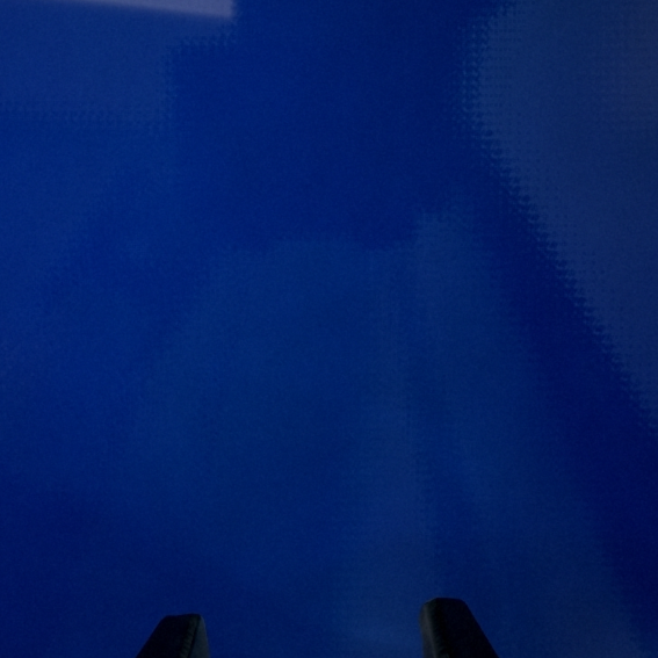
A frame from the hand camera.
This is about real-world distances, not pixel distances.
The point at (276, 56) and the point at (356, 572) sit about 119 mm from each other.
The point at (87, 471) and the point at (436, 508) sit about 77 mm from each other.
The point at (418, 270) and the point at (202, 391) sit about 50 mm from each other.
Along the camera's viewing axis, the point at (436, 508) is 178 mm out.
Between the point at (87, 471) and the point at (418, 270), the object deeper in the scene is the point at (87, 471).
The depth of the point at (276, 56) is 128 mm.
